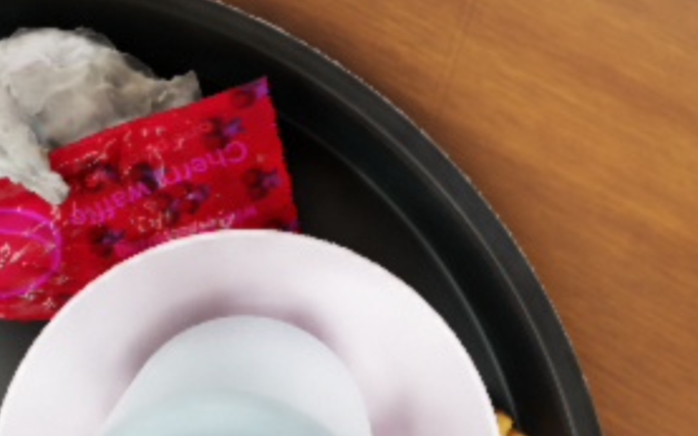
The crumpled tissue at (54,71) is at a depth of 0.16 metres.
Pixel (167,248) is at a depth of 0.13 metres.
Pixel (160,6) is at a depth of 0.17 metres.
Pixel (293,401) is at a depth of 0.10 metres.
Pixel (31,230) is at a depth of 0.15 metres.
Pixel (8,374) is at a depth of 0.17 metres.
